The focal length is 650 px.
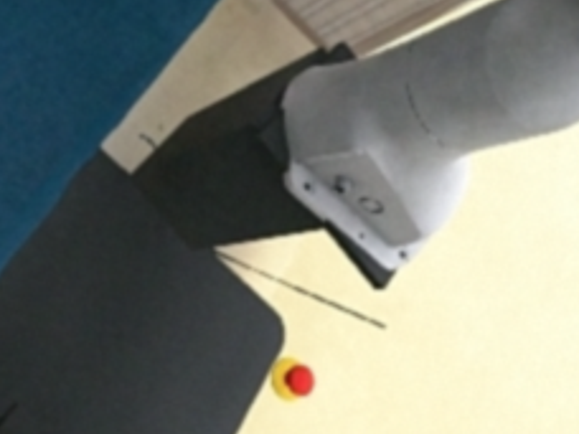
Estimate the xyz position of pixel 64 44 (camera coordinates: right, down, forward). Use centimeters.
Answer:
(-19.7, -15.2, 53.7)

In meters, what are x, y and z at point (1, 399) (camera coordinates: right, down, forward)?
(-0.428, 0.275, 0.923)

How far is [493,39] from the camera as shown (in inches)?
20.54

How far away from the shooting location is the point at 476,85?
53.5 cm

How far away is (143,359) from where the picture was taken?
1084 mm

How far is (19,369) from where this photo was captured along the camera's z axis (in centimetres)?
94.6

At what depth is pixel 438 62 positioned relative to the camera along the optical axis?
21.85 inches

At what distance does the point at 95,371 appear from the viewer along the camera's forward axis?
1.026 metres

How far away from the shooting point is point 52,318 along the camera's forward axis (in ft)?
3.247

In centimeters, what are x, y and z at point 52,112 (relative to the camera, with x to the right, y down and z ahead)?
(-20.1, -8.8, 52.1)

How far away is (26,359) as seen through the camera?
95.6 cm

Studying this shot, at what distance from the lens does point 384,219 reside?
27.18 inches
